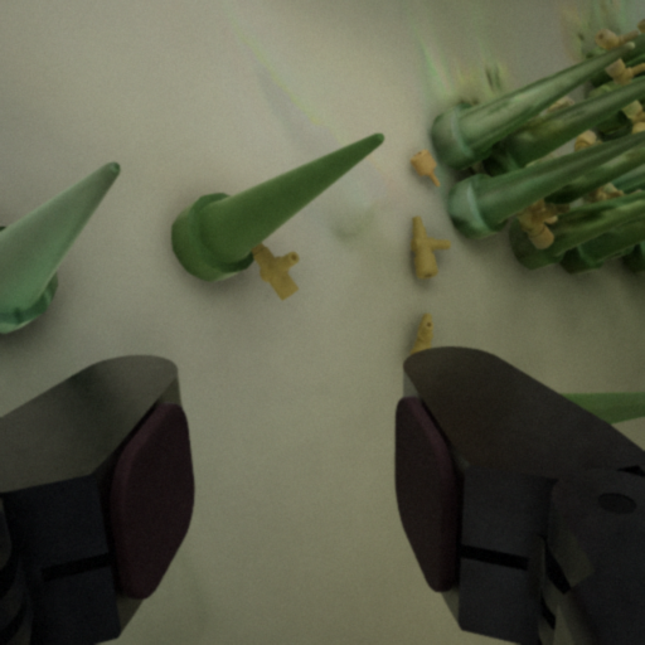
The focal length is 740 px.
How far does the yellow valve near x=426, y=258 lie from the point of view of this shot, in inches?
13.1
Need depth of the small plastic fitting near x=425, y=168 from the camera. Give it in inches.
13.7
What distance is the spot at x=621, y=166 from the camera at, in inches?
14.2
